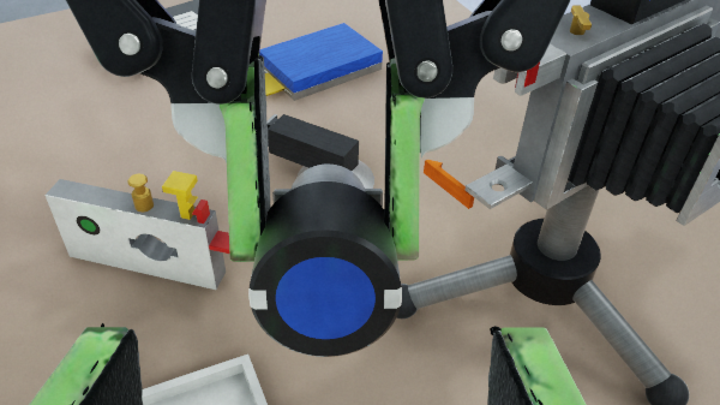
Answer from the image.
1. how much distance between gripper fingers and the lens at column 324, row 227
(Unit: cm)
3.7
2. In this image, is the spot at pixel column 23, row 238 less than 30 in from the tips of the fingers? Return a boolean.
True
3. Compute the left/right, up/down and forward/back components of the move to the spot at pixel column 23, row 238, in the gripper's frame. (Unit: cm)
left 20.7, then down 9.5, then forward 32.5
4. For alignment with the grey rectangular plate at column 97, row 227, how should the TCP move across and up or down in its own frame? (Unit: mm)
left 141, then down 74
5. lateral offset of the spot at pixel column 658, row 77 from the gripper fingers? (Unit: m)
right 0.132
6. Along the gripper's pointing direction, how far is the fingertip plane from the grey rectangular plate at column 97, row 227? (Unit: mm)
286
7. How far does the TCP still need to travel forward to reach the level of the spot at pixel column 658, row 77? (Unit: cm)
17.1
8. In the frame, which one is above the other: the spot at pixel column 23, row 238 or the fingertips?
The spot at pixel column 23, row 238
